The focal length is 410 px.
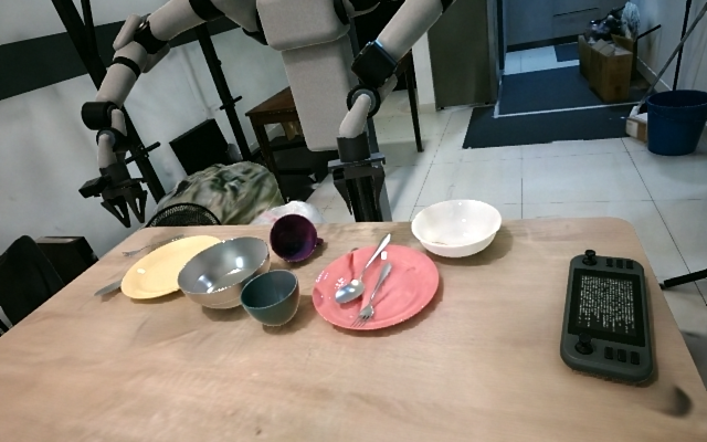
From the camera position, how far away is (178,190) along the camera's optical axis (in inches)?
82.60

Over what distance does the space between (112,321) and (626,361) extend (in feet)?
2.875

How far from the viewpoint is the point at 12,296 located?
1.748 m

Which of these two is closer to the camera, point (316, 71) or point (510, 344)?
point (510, 344)

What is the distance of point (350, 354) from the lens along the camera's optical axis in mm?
619

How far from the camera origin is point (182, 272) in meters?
0.786

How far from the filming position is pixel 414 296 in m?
0.690

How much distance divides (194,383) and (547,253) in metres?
0.621

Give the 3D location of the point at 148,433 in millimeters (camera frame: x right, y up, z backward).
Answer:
(-286, -297, -574)

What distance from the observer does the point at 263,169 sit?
7.427 feet

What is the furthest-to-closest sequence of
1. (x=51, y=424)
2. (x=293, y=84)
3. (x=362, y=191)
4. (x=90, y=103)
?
1. (x=362, y=191)
2. (x=293, y=84)
3. (x=90, y=103)
4. (x=51, y=424)

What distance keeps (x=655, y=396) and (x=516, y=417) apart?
157mm

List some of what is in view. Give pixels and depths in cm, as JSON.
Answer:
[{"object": "purple cup", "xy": [301, 235], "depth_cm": 90.2}, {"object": "dark teal cup", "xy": [277, 291], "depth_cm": 74.2}, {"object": "handheld controller", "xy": [613, 317], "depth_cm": 54.2}, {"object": "white dish", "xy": [444, 224], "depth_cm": 83.7}, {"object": "silver spoon", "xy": [349, 292], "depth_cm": 73.3}, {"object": "coral-pink plate", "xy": [387, 303], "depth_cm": 69.2}]

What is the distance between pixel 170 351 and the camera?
0.709 metres

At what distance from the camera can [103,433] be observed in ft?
1.937

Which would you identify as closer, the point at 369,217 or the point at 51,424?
the point at 51,424

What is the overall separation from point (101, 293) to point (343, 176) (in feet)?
1.983

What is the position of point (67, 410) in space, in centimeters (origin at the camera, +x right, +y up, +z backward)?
(-44.7, -29.6, -64.3)
